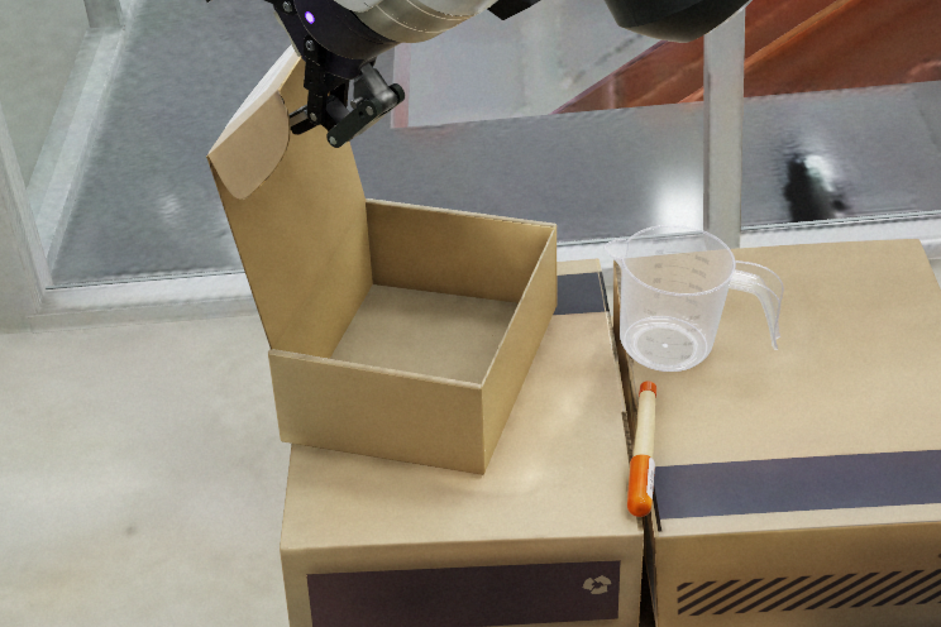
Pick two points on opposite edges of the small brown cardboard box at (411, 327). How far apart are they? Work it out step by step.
Real size ≈ 26.1 cm
Opposite edges: (220, 197), (516, 399)
Apparent size = √((516 − 220)² + (399 − 197)²) = 358 px
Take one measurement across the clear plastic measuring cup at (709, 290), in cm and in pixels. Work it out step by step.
Real size ≈ 11.4 cm
Opposite edges: (621, 307), (779, 278)
Apparent size = √((779 − 621)² + (307 − 278)²) = 161 px
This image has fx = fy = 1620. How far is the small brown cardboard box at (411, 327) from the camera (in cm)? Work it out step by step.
Depth = focal length × real size ÷ apparent size = 1620 × 26.1 ÷ 358 = 118.1 cm
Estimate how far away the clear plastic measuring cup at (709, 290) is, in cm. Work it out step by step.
Depth = focal length × real size ÷ apparent size = 1620 × 11.4 ÷ 161 = 114.7 cm
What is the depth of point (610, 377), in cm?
120.6
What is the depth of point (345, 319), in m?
1.272
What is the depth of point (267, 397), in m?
2.389
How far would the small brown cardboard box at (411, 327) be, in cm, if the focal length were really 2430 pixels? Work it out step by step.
Depth = focal length × real size ÷ apparent size = 2430 × 26.1 ÷ 358 = 177.2 cm
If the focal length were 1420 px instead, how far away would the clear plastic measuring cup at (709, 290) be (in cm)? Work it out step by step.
Depth = focal length × real size ÷ apparent size = 1420 × 11.4 ÷ 161 = 100.5 cm
